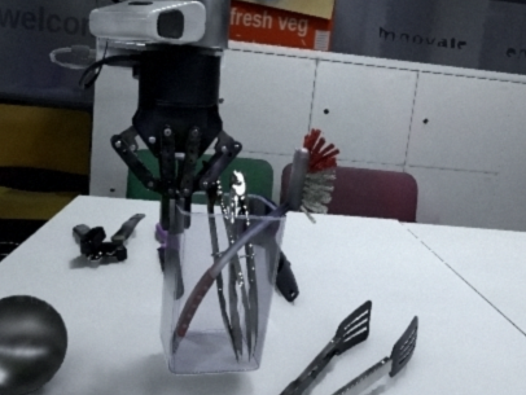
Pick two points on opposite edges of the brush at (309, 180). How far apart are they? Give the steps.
Real span ≈ 4.5 cm
Edge pixels: (291, 172), (332, 190)
Apparent span = √((332 - 291)² + (190 - 172)²) = 45 px
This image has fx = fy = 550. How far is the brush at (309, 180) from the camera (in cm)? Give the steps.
Depth = focal length · real span / apparent span = 550 · 4.5 / 45 = 55.0 cm
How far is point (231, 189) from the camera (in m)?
0.605
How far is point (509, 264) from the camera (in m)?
1.087
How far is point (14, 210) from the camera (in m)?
1.943
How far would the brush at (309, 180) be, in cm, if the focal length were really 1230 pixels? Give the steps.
Depth = focal length · real span / apparent span = 1230 · 4.5 / 45 = 123.0 cm
